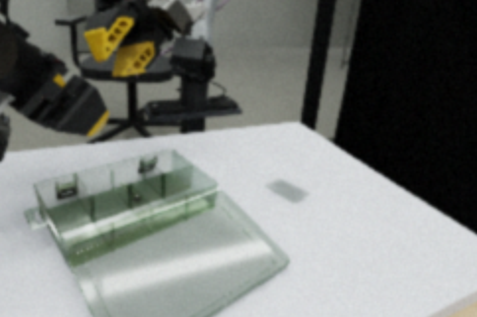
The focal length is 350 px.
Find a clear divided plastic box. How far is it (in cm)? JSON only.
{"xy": [140, 298], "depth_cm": 32.6}
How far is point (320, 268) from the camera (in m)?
0.398
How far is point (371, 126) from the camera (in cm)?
176.7
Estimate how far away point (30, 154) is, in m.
0.574
